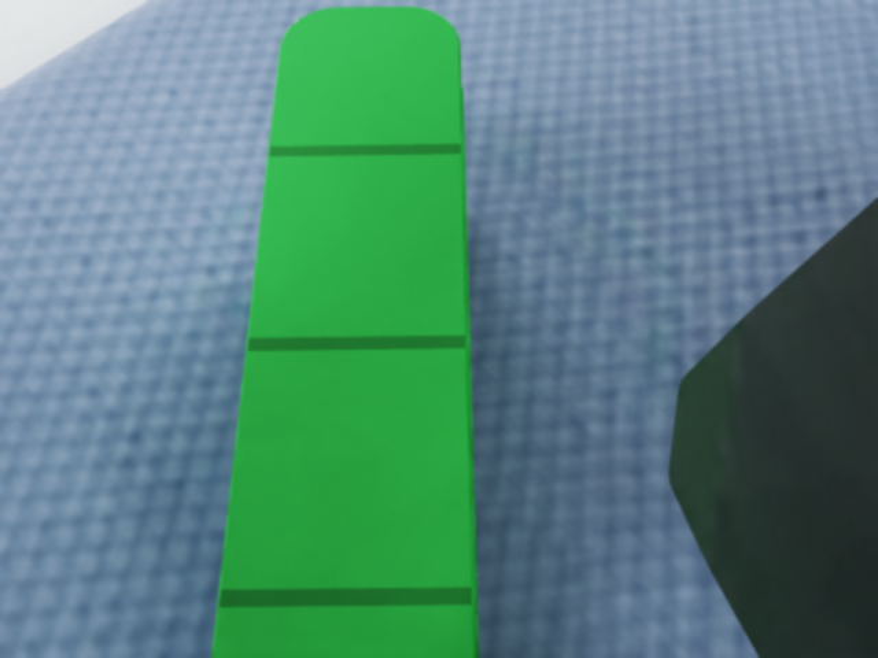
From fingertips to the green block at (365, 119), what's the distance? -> 2.4 in
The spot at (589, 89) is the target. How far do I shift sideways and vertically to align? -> 2.0 in right, then 0.7 in up
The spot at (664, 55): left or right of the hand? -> right
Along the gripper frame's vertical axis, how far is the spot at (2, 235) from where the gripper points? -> 0.4 in down
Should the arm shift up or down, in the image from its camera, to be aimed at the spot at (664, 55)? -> up
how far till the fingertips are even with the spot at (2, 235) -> 4.2 in
